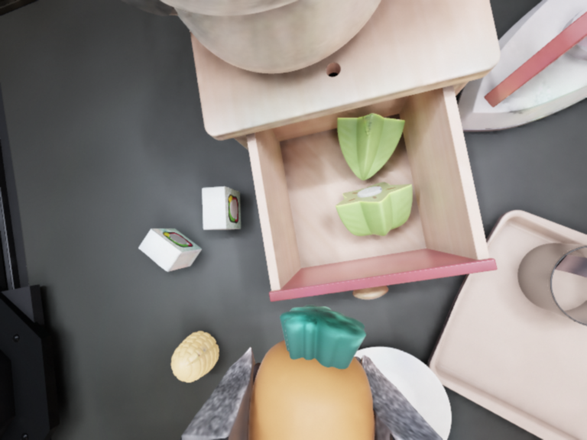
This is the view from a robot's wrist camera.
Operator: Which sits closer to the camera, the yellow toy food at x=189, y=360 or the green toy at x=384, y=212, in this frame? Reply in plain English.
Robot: Out of the yellow toy food at x=189, y=360 and the green toy at x=384, y=212, closest to the camera is the green toy.
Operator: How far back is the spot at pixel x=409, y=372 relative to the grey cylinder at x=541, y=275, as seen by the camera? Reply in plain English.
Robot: Along the optical axis, the spot at pixel x=409, y=372 is offset behind the grey cylinder at x=541, y=275 by 32 mm.
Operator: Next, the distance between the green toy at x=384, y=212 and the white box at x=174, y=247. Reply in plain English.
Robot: The green toy at x=384, y=212 and the white box at x=174, y=247 sit about 174 mm from each other.
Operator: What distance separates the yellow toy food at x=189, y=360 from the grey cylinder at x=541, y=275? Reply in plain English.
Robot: Taking depth into account, the yellow toy food at x=189, y=360 and the grey cylinder at x=541, y=275 are 276 mm apart.
